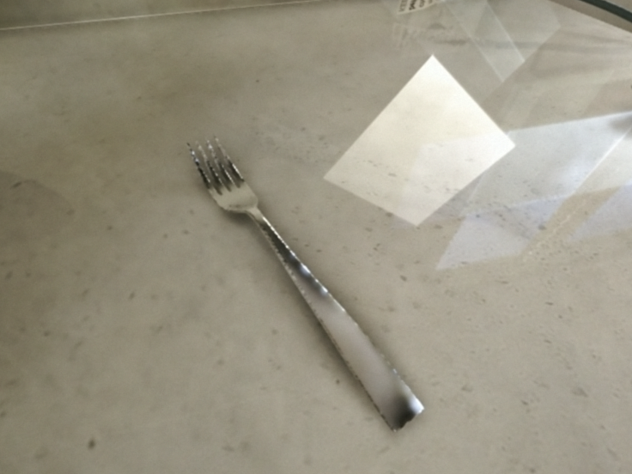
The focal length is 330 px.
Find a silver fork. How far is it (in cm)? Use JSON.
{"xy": [376, 372], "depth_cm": 13.2}
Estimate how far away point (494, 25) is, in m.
0.382
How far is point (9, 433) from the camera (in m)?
0.124
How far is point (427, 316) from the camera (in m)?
0.151
